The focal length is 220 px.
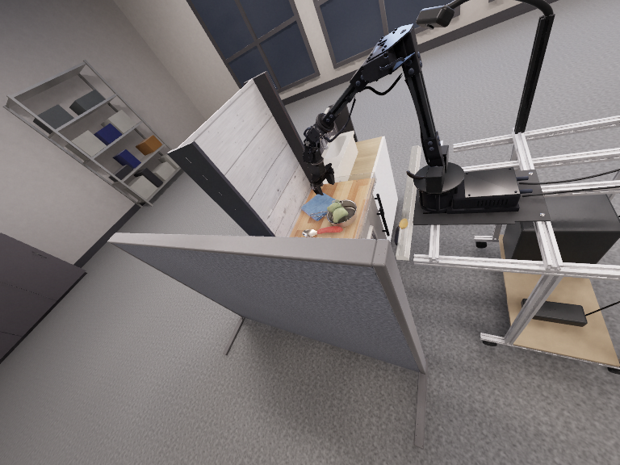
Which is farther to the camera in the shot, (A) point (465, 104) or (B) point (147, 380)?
(A) point (465, 104)

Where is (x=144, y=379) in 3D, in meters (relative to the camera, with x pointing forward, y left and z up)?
(1.432, 1.077, -0.956)

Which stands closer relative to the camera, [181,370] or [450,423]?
[450,423]

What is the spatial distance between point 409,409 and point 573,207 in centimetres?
86.1

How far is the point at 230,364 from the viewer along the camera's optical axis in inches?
48.56

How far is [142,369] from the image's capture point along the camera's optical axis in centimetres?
149.4

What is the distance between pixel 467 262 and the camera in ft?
1.59

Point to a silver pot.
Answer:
(347, 204)

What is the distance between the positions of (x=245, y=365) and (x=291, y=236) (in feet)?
2.87

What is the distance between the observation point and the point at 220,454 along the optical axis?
97.7 centimetres

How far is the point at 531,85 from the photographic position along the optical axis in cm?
53.5

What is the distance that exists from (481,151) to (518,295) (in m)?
1.02

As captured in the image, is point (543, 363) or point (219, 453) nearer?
point (543, 363)

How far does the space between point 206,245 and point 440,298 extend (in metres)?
1.00

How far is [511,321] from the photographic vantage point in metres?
0.77

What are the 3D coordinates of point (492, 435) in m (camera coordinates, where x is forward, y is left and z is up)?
(0.690, -0.575, -0.639)

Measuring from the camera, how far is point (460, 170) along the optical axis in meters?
0.51

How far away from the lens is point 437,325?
0.93 m
